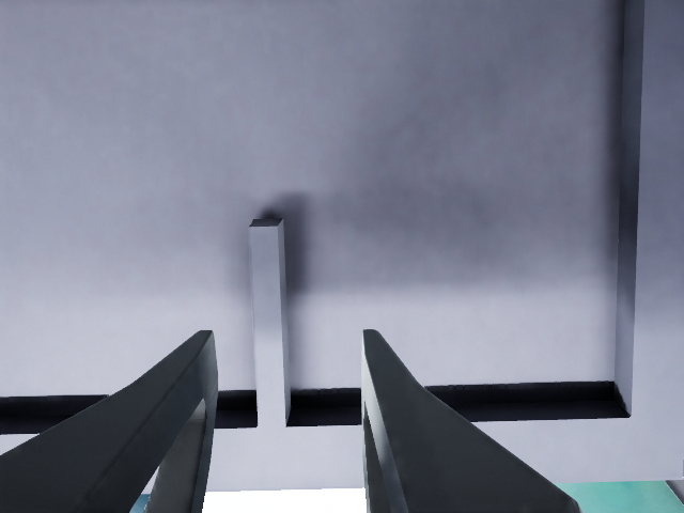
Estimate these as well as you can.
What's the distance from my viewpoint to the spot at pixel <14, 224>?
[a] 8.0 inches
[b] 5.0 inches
[a]
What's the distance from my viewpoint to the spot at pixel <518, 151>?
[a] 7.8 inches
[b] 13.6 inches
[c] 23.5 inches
[a]
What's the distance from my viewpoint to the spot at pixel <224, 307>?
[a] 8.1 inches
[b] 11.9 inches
[a]
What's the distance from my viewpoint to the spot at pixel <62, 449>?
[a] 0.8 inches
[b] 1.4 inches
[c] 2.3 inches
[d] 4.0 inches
[d]
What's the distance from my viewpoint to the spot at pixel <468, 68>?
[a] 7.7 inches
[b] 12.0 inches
[a]
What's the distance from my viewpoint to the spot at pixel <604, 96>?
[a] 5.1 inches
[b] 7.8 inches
[b]
